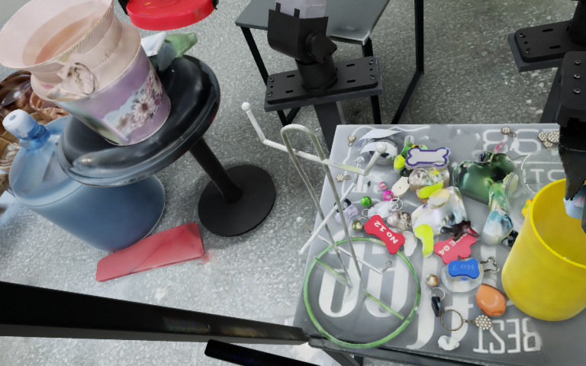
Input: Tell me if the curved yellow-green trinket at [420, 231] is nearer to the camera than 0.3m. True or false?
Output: false
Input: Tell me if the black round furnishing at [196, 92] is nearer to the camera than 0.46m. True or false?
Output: false
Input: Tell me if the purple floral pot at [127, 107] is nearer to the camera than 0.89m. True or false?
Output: true
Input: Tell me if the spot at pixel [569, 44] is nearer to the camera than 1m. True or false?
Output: true
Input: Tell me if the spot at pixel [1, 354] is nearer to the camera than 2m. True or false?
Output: true
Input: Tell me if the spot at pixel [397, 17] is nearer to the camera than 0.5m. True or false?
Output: false
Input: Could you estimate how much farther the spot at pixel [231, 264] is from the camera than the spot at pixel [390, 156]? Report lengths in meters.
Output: 0.443
